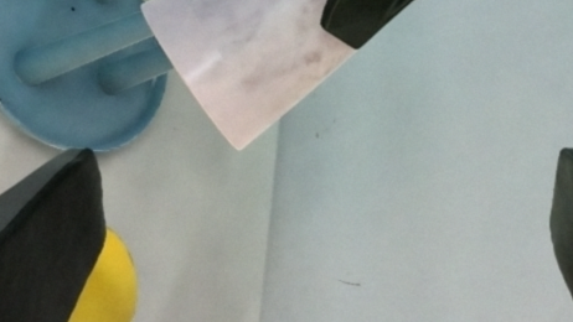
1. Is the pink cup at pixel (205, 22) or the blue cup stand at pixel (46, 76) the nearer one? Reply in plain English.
The pink cup, I think.
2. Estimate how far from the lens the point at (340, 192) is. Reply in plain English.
Depth: 69.0 centimetres.
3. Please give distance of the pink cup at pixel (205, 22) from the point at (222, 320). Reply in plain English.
37.7 centimetres or so.
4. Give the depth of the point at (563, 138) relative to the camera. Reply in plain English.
It's roughly 58.4 centimetres from the lens.
